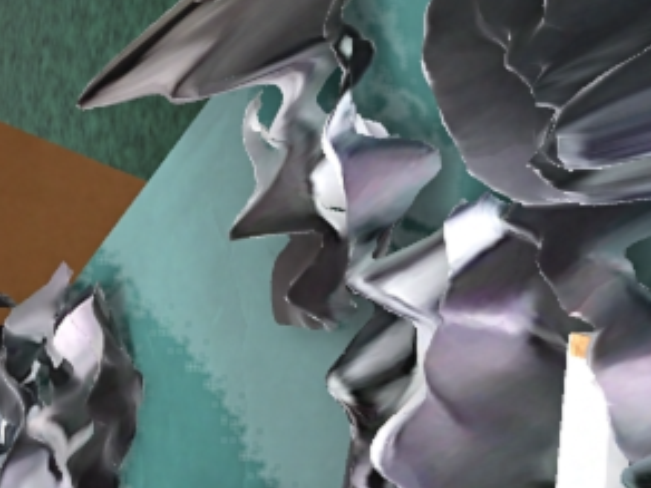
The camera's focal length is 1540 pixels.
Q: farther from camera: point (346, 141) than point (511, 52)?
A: yes
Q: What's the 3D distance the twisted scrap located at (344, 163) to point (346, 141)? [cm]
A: ~0.7 centimeters
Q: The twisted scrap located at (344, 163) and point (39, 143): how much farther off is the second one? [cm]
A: That's about 108.0 centimeters.
